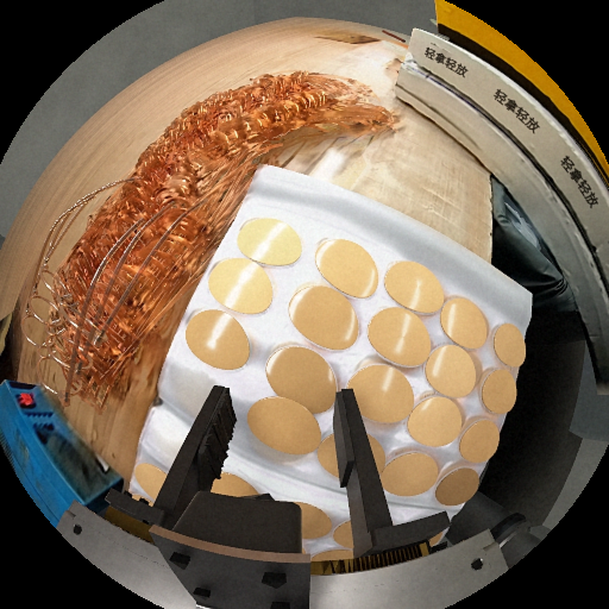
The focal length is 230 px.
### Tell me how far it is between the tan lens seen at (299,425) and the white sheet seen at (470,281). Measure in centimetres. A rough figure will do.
17 cm or so.

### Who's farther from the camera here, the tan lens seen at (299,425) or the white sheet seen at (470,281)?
That's the white sheet.

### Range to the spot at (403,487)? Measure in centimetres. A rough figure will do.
Depth: 12 cm.

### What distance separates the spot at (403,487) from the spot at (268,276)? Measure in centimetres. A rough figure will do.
Close to 18 cm.

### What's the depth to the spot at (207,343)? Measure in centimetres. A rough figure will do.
Close to 14 cm.

